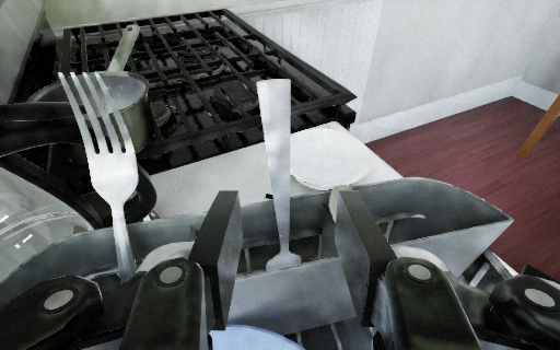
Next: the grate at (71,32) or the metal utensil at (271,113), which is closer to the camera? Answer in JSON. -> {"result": "metal utensil"}
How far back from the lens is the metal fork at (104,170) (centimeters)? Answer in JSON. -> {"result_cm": 16.8}
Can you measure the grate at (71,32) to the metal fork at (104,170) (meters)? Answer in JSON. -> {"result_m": 0.975}
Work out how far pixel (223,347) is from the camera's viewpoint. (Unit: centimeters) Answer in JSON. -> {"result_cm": 18.7}
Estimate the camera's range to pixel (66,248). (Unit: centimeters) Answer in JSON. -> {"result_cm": 18.1}
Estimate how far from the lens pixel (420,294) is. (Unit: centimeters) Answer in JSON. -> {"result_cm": 5.1}
